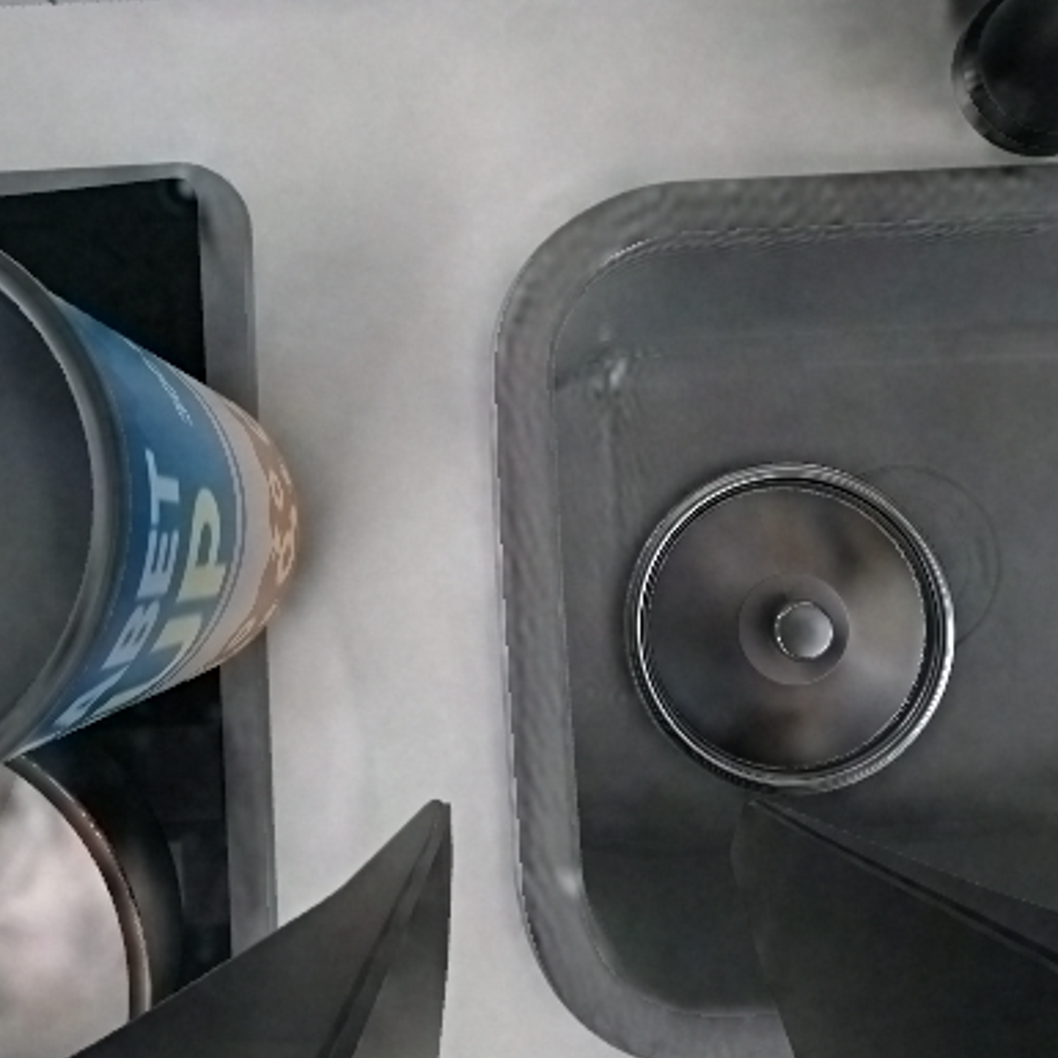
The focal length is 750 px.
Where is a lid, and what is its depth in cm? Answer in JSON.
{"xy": [823, 685], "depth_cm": 21.6}
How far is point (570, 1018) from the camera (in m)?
0.154
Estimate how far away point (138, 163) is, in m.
0.161
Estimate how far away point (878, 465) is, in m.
0.225
